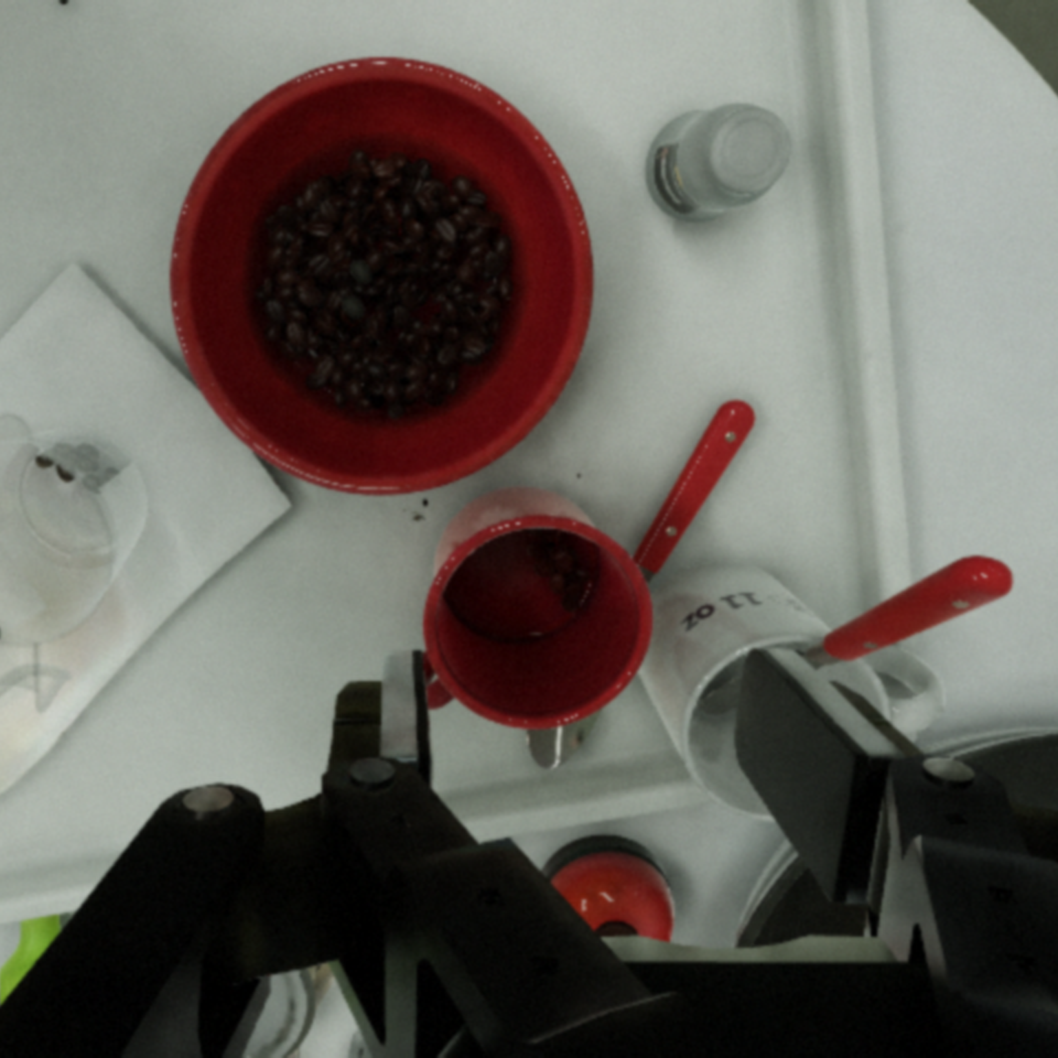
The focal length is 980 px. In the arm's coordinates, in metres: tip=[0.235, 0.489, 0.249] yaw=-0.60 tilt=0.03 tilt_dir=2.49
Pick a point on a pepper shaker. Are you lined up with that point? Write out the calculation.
Pepper shaker: at (710, 144)
Going straight down, the gripper lands at: (485, 434)
Gap right in the image ~ 0.077 m
Gap up in the image ~ 0.109 m
Image right, in the arm's axes = (cos(yaw), sin(yaw)) = (cos(-0.60), sin(-0.60)) = (0.825, -0.565)
Image up, in the arm's axes = (-sin(yaw), cos(yaw)) = (0.565, 0.825)
Move = gap right * image right + gap up * image up = 0.077 * (0.825, -0.565) + 0.109 * (0.565, 0.825) = (0.125, 0.046) m
New position = tip + move = (0.235, 0.489) + (0.125, 0.046) = (0.360, 0.535) m
Distance to move = sqrt(0.125**2 + 0.046**2) = 0.133 m
Lined up (within 0.02 m)? 0.133 >= 0.02, so no
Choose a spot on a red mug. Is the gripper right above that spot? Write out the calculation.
Red mug: at (494, 655)
Going straight down, the gripper lands at: (485, 434)
Gap right in the image ~ 0.009 m
Gap up in the image ~ -0.108 m
Image right, in the arm's axes = (cos(yaw), sin(yaw)) = (cos(-0.60), sin(-0.60)) = (0.825, -0.565)
Image up, in the arm's axes = (-sin(yaw), cos(yaw)) = (0.565, 0.825)
Move = gap right * image right + gap up * image up = 0.009 * (0.825, -0.565) + (-0.108) * (0.565, 0.825) = (-0.054, -0.094) m
New position = tip + move = (0.235, 0.489) + (-0.054, -0.094) = (0.181, 0.395) m
Distance to move = sqrt((-0.054)**2 + (-0.094)**2) = 0.108 m
Lined up (within 0.02 m)? 0.108 >= 0.02, so no
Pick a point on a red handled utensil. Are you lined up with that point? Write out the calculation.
Red handled utensil: at (959, 594)
Going straight down, the gripper lands at: (485, 434)
Gap right in the image ~ 0.132 m
Gap up in the image ~ -0.025 m
Image right, in the arm's axes = (cos(yaw), sin(yaw)) = (cos(-0.60), sin(-0.60)) = (0.825, -0.565)
Image up, in the arm's axes = (-sin(yaw), cos(yaw)) = (0.565, 0.825)
Move = gap right * image right + gap up * image up = 0.132 * (0.825, -0.565) + (-0.025) * (0.565, 0.825) = (0.095, -0.095) m
New position = tip + move = (0.235, 0.489) + (0.095, -0.095) = (0.330, 0.394) m
Distance to move = sqrt(0.095**2 + (-0.095)**2) = 0.134 m
Lined up (within 0.02 m)? 0.134 >= 0.02, so no
